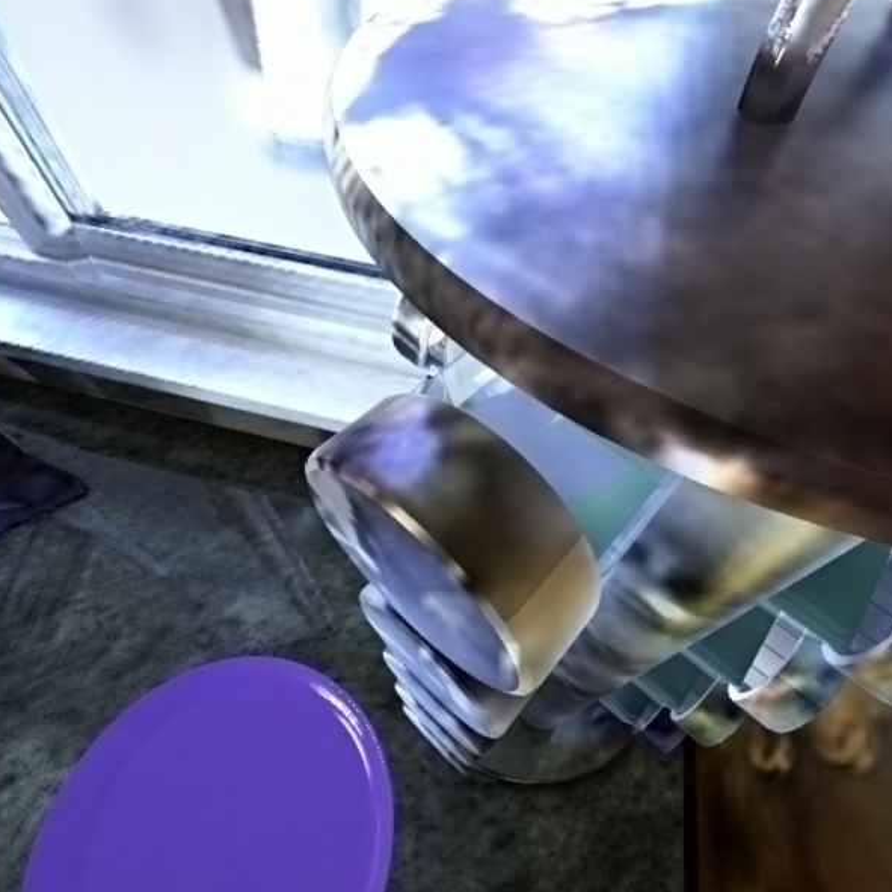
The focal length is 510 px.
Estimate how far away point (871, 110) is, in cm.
6.6
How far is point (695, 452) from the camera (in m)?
0.04
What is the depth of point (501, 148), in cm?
6.4
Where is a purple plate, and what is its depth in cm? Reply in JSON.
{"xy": [181, 818], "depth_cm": 28.9}
